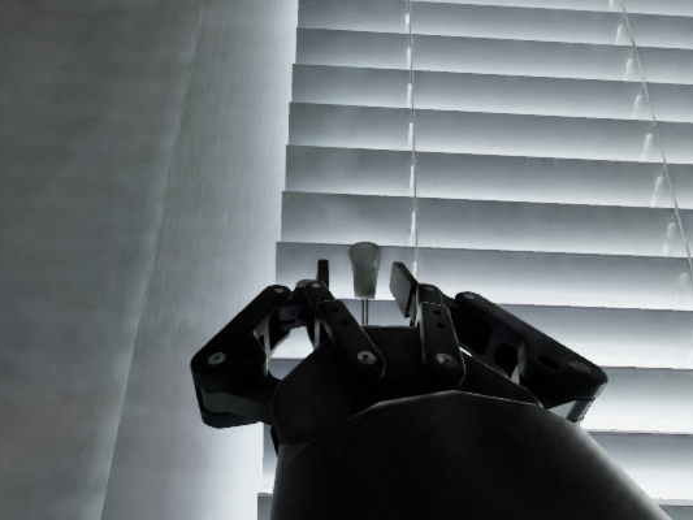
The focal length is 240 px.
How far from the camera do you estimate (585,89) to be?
0.257 m

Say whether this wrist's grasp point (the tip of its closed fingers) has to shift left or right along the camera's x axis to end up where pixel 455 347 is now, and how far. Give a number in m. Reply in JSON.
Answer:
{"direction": "right", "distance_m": 0.029}

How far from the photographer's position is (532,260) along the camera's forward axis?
0.214 metres

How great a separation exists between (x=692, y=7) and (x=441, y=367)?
0.512m

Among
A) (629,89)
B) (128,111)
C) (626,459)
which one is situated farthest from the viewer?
(128,111)

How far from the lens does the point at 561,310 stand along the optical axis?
207 millimetres

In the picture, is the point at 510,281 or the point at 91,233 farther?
the point at 91,233

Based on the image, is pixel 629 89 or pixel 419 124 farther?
pixel 629 89

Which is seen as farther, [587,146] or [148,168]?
[148,168]

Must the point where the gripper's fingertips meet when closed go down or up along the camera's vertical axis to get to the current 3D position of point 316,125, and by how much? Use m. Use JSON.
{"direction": "up", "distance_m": 0.132}

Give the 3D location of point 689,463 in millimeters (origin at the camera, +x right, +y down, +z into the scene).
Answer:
(240, 145, 198)

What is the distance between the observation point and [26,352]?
0.219 m

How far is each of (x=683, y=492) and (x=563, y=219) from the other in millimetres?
212

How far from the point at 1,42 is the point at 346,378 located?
0.606 meters

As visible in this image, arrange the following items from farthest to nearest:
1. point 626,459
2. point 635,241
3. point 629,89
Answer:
point 629,89 → point 635,241 → point 626,459

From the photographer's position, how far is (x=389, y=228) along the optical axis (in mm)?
212

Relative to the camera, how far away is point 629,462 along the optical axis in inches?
7.62

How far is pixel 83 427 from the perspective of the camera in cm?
21.3

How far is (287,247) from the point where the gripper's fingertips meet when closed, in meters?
0.060

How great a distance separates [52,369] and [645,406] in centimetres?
52.1

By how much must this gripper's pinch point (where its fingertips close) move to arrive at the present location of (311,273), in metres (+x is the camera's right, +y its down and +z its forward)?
(-0.037, 0.002, 0.016)

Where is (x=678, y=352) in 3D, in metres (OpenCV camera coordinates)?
(0.260, 0.074, 0.221)

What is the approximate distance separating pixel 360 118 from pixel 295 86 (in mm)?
71

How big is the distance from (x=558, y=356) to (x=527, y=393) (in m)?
0.024

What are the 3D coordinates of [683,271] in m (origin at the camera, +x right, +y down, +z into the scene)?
(0.273, 0.009, 0.229)

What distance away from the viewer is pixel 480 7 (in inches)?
10.38

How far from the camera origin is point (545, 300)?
218 mm
